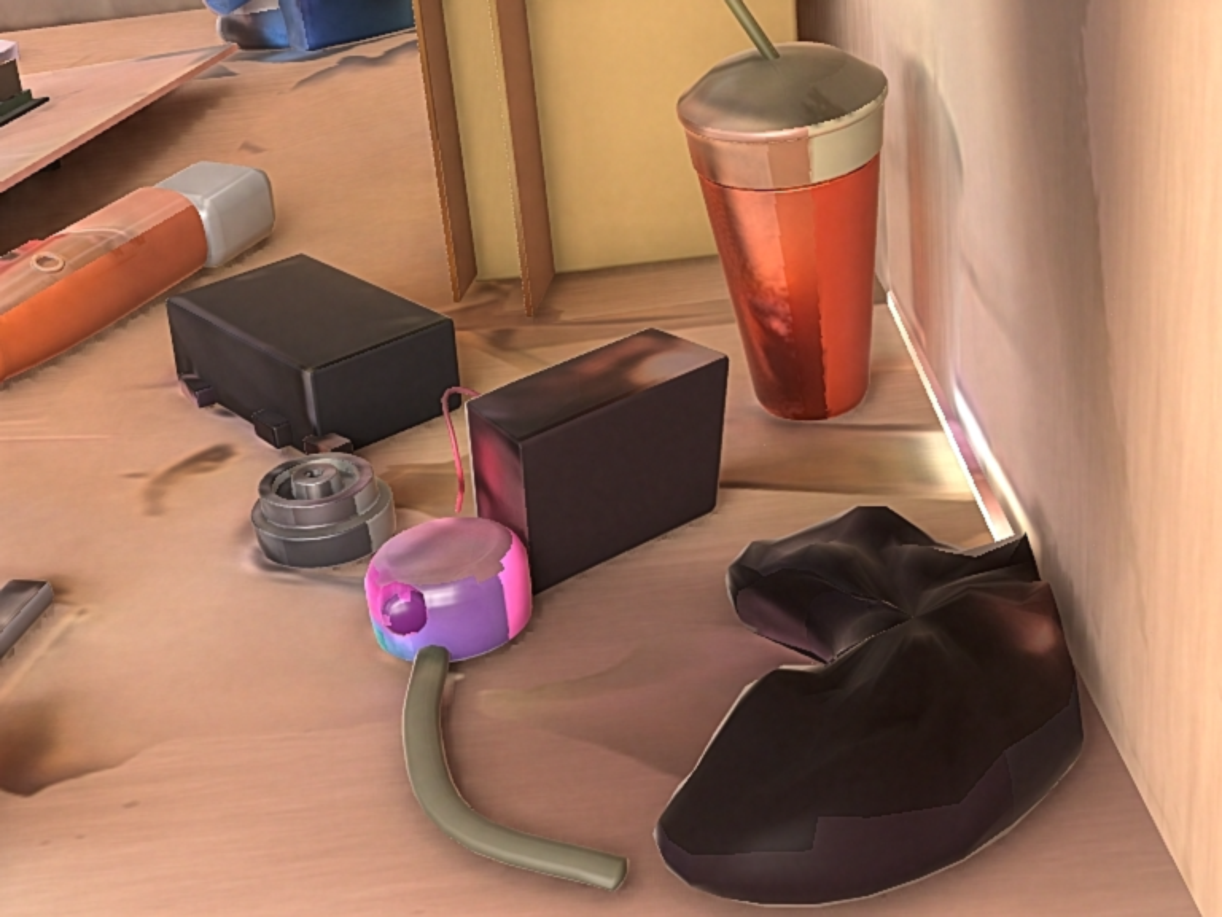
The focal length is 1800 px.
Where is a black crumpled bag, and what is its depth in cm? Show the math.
Position in the image: (850, 750)
Endpoints: (741, 691), (1080, 753)
Span in the image = √((1080 − 741)² + (753 − 691)²) = 345 px
Real span ≈ 11.2 cm
Distance from the camera = focal length × real span ÷ span in the image = 1800 × 11.2 ÷ 345 = 58.4 cm
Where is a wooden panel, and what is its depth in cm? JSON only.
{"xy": [38, 139], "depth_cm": 118.2}
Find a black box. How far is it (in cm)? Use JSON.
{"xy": [354, 351], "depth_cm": 85.2}
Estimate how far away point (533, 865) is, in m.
0.58
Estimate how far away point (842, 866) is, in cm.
54.2
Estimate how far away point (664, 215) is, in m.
1.03
